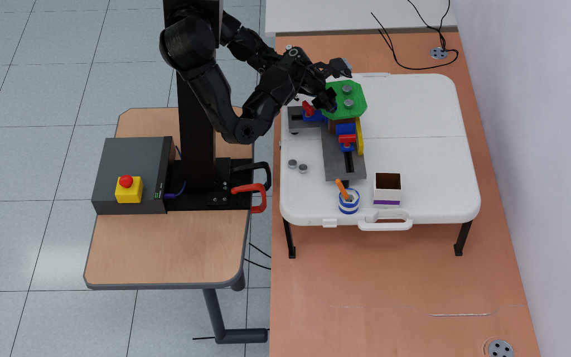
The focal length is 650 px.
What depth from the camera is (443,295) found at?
5.756 ft

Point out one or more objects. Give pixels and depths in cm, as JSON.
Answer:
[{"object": "emergency stop box", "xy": [128, 189], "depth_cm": 183.8}, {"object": "striped cylindrical container", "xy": [348, 209], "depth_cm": 164.3}, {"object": "jig", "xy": [348, 159], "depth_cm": 171.4}]

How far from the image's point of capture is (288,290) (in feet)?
5.844

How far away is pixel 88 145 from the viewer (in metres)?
3.120

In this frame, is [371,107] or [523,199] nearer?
[523,199]

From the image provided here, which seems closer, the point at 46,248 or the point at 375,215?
the point at 375,215

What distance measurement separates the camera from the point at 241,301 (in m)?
2.575

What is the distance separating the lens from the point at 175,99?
10.823 ft

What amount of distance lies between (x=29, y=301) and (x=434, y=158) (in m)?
1.750

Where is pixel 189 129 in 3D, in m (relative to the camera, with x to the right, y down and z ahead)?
(-0.255, -0.130, 1.732)

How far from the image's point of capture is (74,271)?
268.6cm

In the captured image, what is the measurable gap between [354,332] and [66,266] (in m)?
1.486

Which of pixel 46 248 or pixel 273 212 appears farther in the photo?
pixel 46 248

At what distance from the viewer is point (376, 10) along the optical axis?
2524mm

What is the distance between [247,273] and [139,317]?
45.9 centimetres

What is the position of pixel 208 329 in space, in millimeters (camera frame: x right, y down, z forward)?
(-298, 585, 2504)

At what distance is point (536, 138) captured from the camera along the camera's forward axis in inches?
64.81

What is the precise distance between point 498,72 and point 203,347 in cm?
144.4
